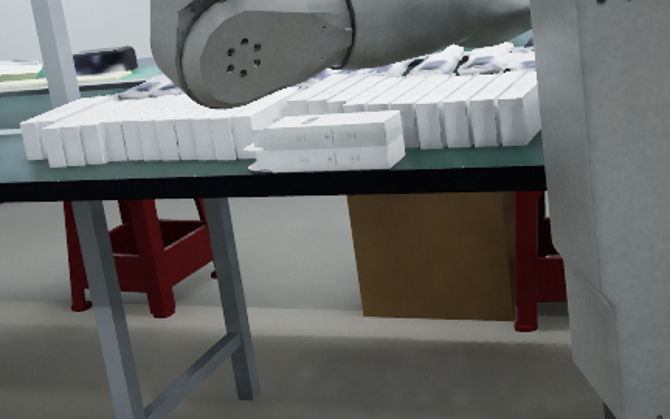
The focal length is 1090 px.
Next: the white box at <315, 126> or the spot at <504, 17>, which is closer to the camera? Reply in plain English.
Checking the white box at <315, 126> against the spot at <504, 17>, the one with less depth is the spot at <504, 17>.
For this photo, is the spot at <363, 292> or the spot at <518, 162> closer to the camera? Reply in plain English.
Weighing the spot at <363, 292> against the spot at <518, 162> for camera distance, the nearer is the spot at <518, 162>.
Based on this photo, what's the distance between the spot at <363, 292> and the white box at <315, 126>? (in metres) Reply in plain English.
A string stretched from the spot at <363, 292> to the white box at <315, 126> would measure 1.53 meters.
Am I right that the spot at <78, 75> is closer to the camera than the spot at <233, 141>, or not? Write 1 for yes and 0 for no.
0
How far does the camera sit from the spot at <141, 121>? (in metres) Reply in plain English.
The spot at <141, 121> appears at a camera distance of 1.55 meters.
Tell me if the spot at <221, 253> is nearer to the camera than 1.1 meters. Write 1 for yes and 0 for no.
0
